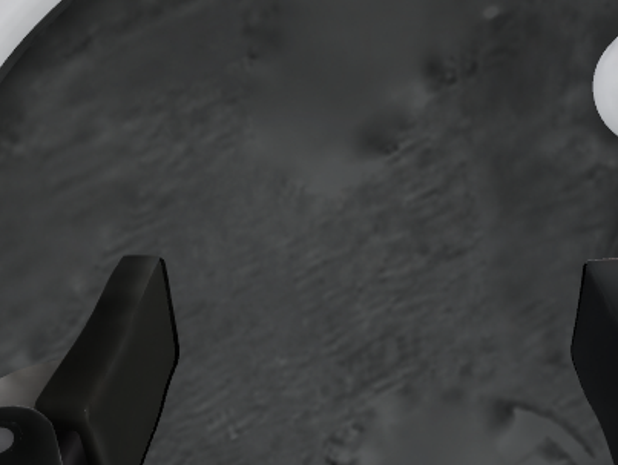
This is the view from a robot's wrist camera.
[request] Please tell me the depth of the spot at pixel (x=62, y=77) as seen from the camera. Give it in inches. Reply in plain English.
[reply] Seen from the camera, the spot at pixel (x=62, y=77) lies at a depth of 8.2 inches.
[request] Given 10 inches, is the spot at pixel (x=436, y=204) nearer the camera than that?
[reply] yes
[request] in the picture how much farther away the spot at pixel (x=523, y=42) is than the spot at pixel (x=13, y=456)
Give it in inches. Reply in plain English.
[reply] Measured from the camera, the spot at pixel (x=523, y=42) sits behind the spot at pixel (x=13, y=456) by 4.6 inches.
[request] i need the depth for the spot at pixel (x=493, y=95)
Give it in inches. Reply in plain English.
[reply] The spot at pixel (x=493, y=95) lies at roughly 7.7 inches from the camera.
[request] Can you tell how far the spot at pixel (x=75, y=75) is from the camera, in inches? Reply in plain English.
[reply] In camera coordinates, the spot at pixel (x=75, y=75) has a depth of 8.2 inches.
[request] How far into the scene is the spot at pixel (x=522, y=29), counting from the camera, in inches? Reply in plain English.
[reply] From the lens, the spot at pixel (x=522, y=29) is about 7.6 inches away.
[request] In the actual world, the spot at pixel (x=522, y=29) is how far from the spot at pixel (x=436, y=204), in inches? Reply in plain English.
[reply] The vector from the spot at pixel (x=522, y=29) to the spot at pixel (x=436, y=204) has a length of 2.2 inches.
